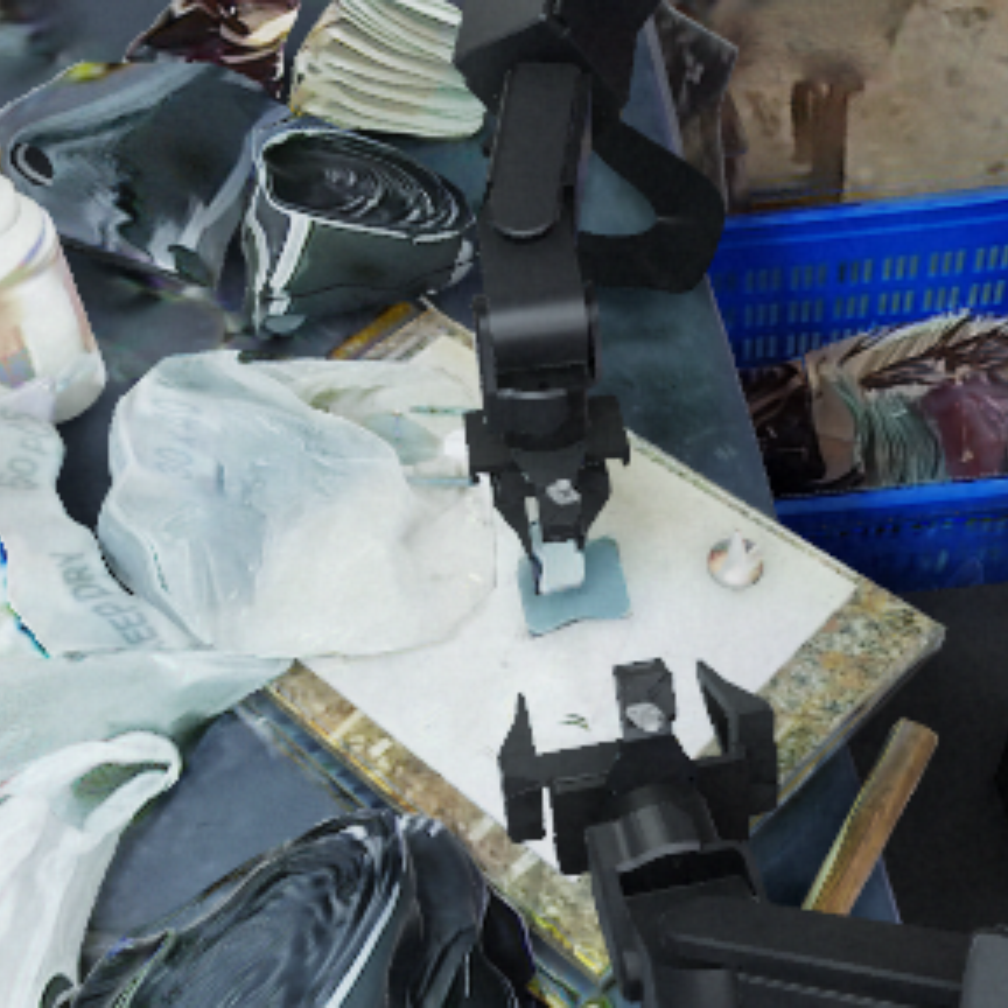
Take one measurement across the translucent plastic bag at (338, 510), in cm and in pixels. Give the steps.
Physical span ~ 26.8 cm
Endpoints: (108, 493), (493, 522)
Span in pixels = sqrt((493 - 108)**2 + (522 - 493)**2) = 386 px
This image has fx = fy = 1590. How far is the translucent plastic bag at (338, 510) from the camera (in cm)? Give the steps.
Depth = focal length * physical span / span in pixels = 1590 * 26.8 / 386 = 110.4 cm
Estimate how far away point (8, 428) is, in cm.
114.6
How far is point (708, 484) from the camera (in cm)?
113.2
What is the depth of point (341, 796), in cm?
101.8
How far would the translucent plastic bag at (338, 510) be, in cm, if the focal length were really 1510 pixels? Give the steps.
Depth = focal length * physical span / span in pixels = 1510 * 26.8 / 386 = 104.8 cm
